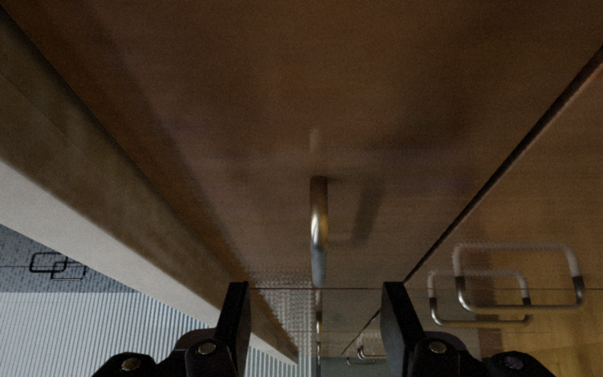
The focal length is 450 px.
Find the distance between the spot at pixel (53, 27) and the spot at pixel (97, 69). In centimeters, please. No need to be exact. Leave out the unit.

2

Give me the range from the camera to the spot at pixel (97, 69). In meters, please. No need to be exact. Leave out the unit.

0.13

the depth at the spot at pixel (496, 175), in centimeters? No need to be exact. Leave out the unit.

21

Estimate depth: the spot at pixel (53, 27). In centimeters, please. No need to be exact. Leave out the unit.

12

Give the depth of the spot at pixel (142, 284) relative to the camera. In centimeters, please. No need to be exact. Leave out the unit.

28

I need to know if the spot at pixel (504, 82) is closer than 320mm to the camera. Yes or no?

yes

